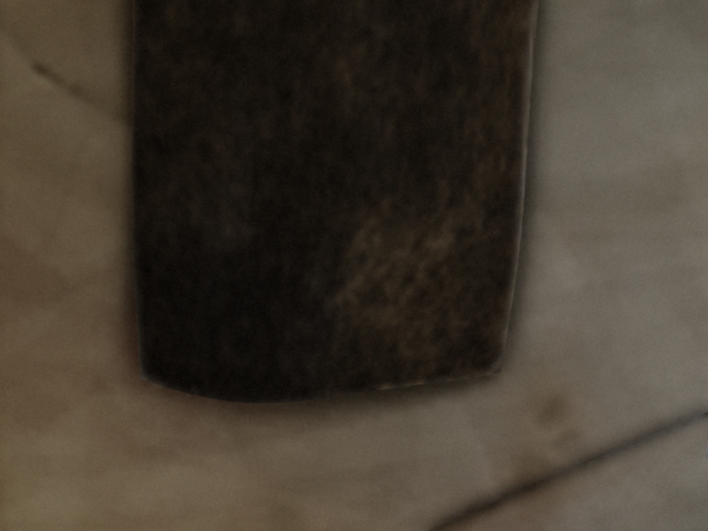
camera range to the point at (232,284)	18 cm
camera range to the point at (479,246)	18 cm
camera range to the point at (454,26)	16 cm
camera range to the point at (1,89)	18 cm
camera range to the point at (267,242)	18 cm
